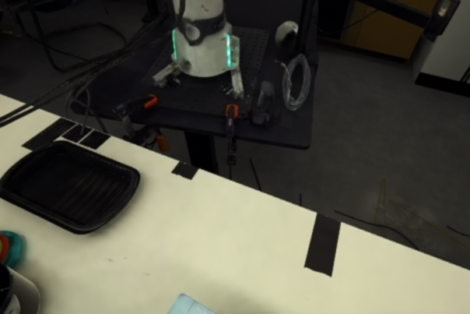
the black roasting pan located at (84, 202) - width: 6.5 inches
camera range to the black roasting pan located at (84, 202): 21.7 inches
